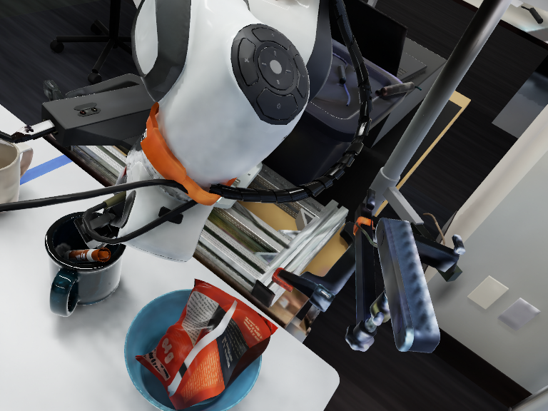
- What's the as-the-crow-flies distance from the chair seen at column 93, row 75 to the red snack bag seen at column 222, row 352?
- Just about 2022 mm.
- camera to the spot at column 40, row 267 distance pls
- It's about 677 mm away.
- Is the chair seen at column 93, row 75 nearer to the camera than the red snack bag seen at column 222, row 352, or the other way round?
- The red snack bag is in front.
- Pick the farther one: the spot at column 260, row 324 or the spot at column 379, row 83.
- The spot at column 379, row 83 lies farther out.
- distance camera the spot at column 183, row 395
- 562 mm.
- Depth check: which is nearer the camera, the spot at column 315, row 369 or the spot at column 243, row 386?
- The spot at column 243, row 386, by the look of it.
- Judging from the image, how far is the spot at column 379, row 83 from the spot at column 260, row 324?
- About 603 mm.
- In this picture, how far from the camera is the spot at column 369, row 51?
- 1104 mm from the camera.
